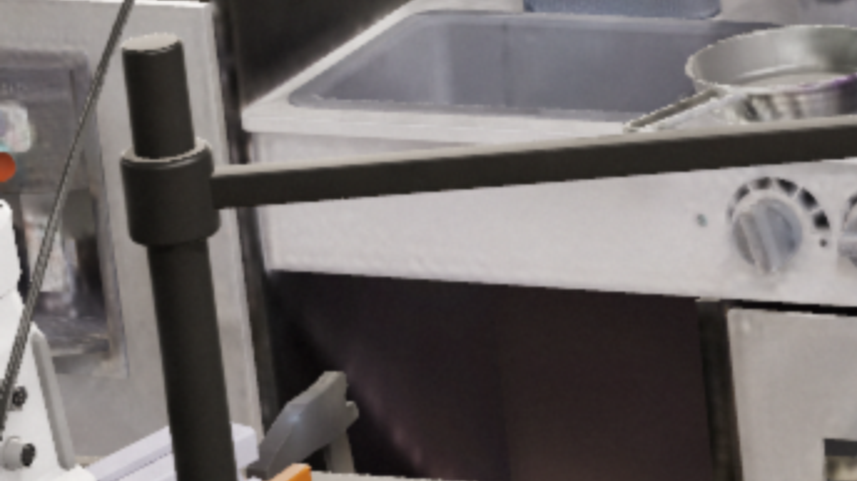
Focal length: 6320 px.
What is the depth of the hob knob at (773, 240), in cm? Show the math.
True size ≈ 4.1 cm
Opposite edges: (742, 209), (792, 259)
Size in the image = √((792 - 742)² + (259 - 209)²) = 71 px
Depth = focal length · true size / size in the image = 6320 · 4.1 / 71 = 365.0 cm
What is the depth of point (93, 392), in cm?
379.7
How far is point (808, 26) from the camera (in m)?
3.66
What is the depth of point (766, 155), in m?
2.80
